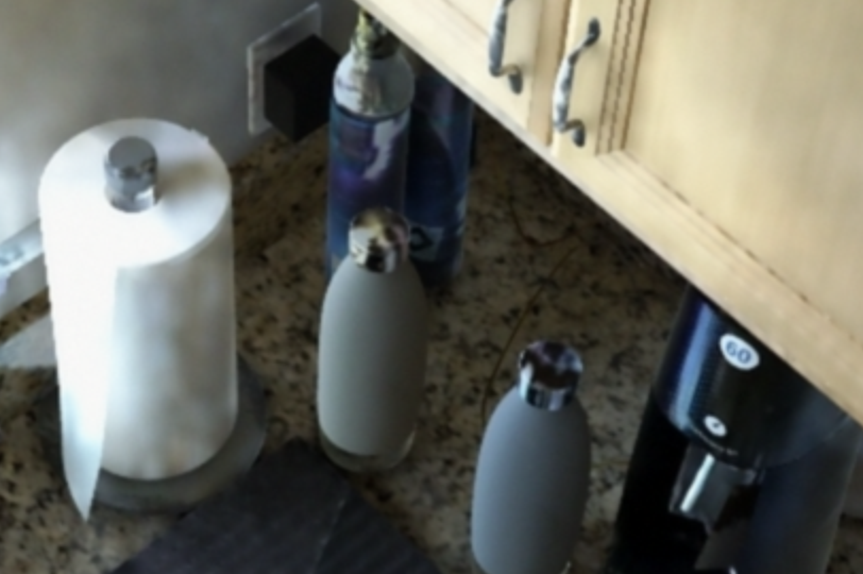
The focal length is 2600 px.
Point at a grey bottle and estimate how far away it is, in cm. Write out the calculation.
Location: (532, 547)
Endpoints: (478, 465), (588, 481)
Size in the image = sqrt((588 - 478)^2 + (481 - 465)^2) = 111 px
Physical size: about 8.1 cm
Depth = focal length * physical size / size in the image = 2600 * 8.1 / 111 = 189.7 cm
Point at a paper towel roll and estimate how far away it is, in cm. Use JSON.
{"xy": [113, 239], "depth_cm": 185.7}
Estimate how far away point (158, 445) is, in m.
2.027
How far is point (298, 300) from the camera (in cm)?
219.6
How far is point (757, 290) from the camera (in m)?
1.528
